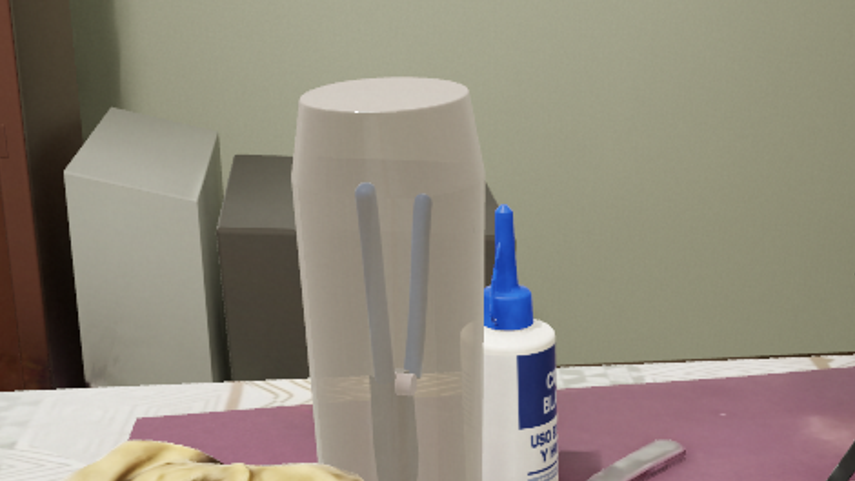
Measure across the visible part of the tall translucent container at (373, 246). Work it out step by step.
Real span ≈ 9.5 cm
Opposite edges: (304, 319), (483, 319)
Span in pixels = 483 − 304 = 179 px
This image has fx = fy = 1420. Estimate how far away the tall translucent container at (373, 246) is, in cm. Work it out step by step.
Depth = focal length × real span / span in pixels = 1420 × 9.5 / 179 = 75.4 cm
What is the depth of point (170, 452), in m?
0.800
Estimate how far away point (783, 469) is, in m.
0.892
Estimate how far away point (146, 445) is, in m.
0.809
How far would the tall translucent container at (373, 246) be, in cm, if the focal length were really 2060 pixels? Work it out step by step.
Depth = focal length × real span / span in pixels = 2060 × 9.5 / 179 = 109.3 cm
